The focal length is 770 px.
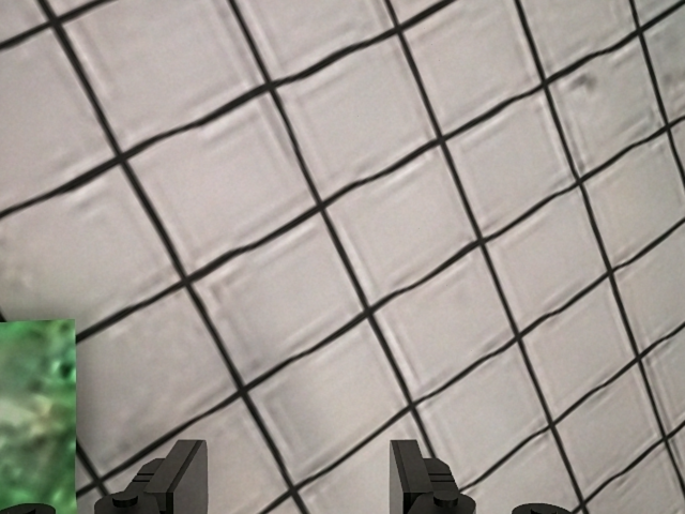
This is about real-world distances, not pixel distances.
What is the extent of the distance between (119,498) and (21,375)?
6.5cm

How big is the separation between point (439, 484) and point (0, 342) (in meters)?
0.117

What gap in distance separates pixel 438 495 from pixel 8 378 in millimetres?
116

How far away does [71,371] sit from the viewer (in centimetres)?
20.5

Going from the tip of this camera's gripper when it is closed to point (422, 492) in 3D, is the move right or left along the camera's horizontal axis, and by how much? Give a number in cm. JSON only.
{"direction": "right", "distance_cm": 2.8}

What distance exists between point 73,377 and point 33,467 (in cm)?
2.5

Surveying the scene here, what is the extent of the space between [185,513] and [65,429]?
5.2 centimetres

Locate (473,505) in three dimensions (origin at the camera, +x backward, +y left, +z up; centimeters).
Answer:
(-15.2, -2.6, -4.9)

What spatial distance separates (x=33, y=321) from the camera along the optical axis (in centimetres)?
20.1

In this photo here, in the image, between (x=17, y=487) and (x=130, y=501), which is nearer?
(x=130, y=501)

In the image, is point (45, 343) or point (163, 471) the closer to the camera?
point (163, 471)

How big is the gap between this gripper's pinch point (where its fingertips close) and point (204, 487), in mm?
24

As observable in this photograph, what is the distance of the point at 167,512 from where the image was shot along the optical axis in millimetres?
161

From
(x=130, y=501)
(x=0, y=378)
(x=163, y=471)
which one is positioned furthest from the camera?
(x=0, y=378)

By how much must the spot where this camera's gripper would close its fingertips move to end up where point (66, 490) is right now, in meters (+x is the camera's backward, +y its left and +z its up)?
(-0.013, 0.063, -0.006)

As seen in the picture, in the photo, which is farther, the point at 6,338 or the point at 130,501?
the point at 6,338

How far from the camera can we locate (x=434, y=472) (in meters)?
0.183

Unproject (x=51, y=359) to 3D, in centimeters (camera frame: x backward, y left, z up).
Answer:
(-20.3, 7.7, -2.7)

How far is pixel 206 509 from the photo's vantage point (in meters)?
0.197

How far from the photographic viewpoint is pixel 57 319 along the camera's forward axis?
0.203 metres

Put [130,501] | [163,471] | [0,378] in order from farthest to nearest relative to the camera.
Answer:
[0,378] > [163,471] > [130,501]

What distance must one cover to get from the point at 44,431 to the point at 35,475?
0.012 meters

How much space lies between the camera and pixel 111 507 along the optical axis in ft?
0.497

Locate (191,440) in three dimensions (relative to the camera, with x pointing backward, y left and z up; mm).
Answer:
(-193, 38, -46)

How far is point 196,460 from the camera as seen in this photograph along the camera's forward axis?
185mm

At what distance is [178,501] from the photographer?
0.165m
